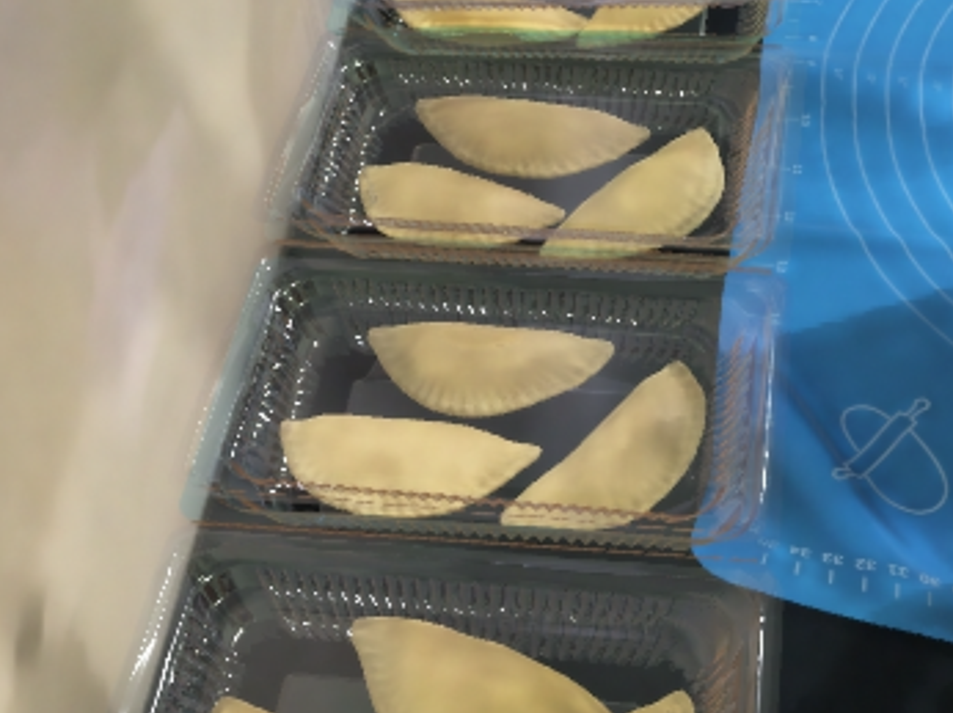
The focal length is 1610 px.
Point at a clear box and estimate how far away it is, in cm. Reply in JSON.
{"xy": [588, 403], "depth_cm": 52.7}
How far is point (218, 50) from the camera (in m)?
0.542
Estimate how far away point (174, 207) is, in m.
0.508
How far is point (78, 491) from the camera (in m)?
0.445
